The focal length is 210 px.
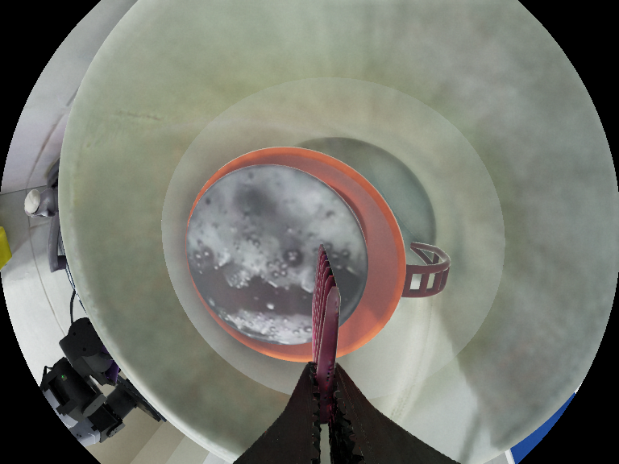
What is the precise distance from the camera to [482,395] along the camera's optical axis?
2.40 inches

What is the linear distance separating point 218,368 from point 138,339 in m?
0.06

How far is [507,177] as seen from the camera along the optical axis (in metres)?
0.06

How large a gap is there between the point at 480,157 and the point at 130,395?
62.1 cm

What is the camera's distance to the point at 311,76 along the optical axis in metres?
0.08

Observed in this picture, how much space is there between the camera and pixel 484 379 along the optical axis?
6.6 centimetres

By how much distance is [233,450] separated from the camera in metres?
0.07

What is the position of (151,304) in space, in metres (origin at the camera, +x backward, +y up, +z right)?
(-0.107, -0.047, -0.102)

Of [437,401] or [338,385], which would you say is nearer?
[338,385]

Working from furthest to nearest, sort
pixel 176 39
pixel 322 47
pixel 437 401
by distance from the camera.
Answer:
pixel 437 401 → pixel 322 47 → pixel 176 39

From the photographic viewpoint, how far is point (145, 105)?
61mm

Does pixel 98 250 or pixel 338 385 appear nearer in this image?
pixel 338 385

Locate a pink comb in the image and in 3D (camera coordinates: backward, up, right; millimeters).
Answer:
(328,284), at (-62, -16, 6)

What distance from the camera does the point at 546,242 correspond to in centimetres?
4.8

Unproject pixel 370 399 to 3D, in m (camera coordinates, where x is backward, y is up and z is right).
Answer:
(-0.118, -0.122, 0.044)

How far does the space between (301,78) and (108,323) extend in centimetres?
16.6

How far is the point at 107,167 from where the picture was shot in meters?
0.07

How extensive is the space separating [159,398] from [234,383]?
0.192 feet
